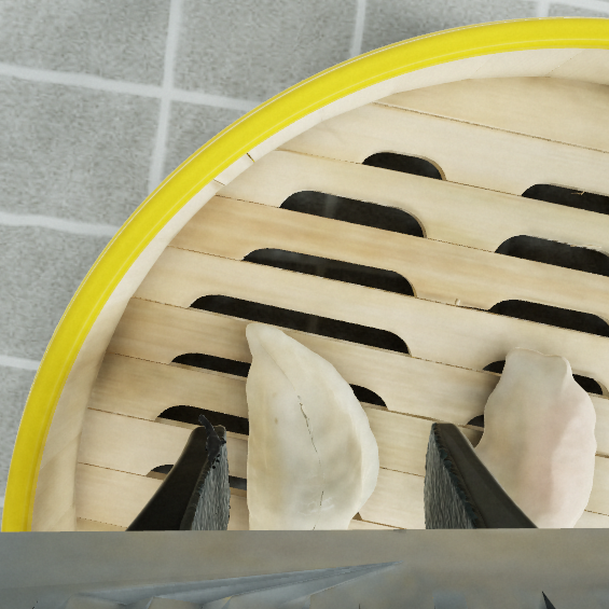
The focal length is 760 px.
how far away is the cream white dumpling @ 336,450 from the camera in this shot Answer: 162 millimeters
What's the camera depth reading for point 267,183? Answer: 179 millimeters
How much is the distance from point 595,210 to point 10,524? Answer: 160 millimeters
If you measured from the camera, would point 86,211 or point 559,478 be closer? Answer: point 559,478
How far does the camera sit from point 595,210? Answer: 204 millimeters
